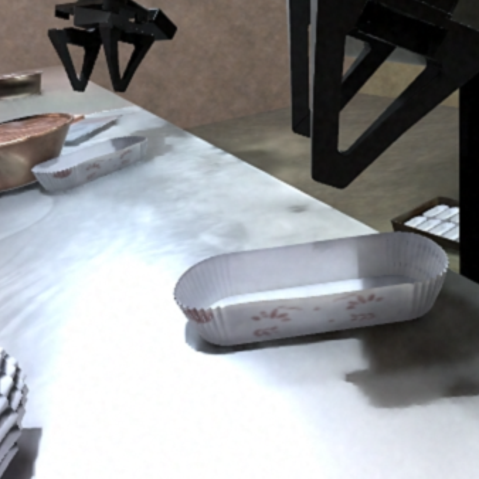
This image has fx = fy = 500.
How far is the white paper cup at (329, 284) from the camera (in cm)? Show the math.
Actual size ≈ 15.3 cm
Edge pixels: (178, 306), (447, 268)
Apparent size = √((447 - 178)² + (306 - 268)²) = 272 px
Depth = focal length · actual size / apparent size = 500 · 15.3 / 272 = 28.1 cm
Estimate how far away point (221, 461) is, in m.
0.20
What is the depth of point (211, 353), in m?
0.26
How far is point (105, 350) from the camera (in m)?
0.27
